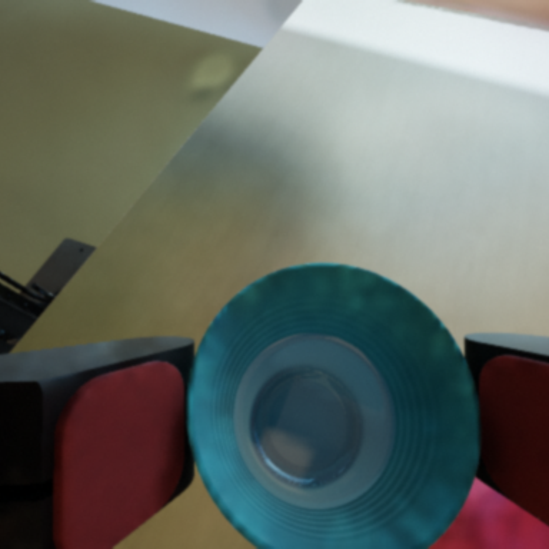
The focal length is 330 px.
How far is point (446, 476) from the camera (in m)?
0.084
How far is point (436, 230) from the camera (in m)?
0.410
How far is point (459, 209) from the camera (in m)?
0.426
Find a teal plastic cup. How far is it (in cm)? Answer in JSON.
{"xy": [355, 356], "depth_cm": 13.5}
